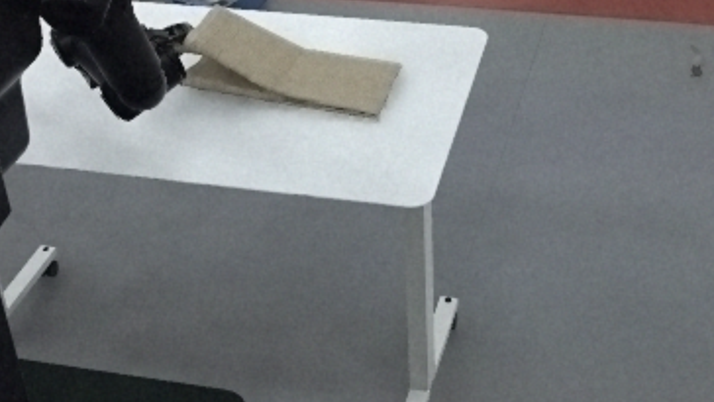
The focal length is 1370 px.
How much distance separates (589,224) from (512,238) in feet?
0.664

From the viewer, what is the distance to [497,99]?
13.060 feet

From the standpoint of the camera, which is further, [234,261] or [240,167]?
[234,261]

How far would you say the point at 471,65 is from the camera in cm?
261.5

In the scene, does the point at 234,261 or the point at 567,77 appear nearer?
the point at 234,261

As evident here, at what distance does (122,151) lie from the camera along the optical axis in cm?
244.0

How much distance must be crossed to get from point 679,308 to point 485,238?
1.706ft

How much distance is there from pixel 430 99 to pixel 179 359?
39.07 inches

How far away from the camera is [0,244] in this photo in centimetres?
353.2

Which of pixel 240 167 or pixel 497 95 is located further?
pixel 497 95

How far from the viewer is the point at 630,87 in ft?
13.112

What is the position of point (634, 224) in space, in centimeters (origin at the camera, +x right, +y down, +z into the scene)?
(70.1, 5.9, 347.2)

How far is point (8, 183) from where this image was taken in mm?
3754

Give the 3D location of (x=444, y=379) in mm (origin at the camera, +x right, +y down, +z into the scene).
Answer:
(194, 398, 3053)

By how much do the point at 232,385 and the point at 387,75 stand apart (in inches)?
35.17

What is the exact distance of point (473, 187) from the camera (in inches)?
143.09

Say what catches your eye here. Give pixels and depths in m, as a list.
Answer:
- long beige towel (255, 51): 2.583 m

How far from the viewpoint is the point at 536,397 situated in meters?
2.995
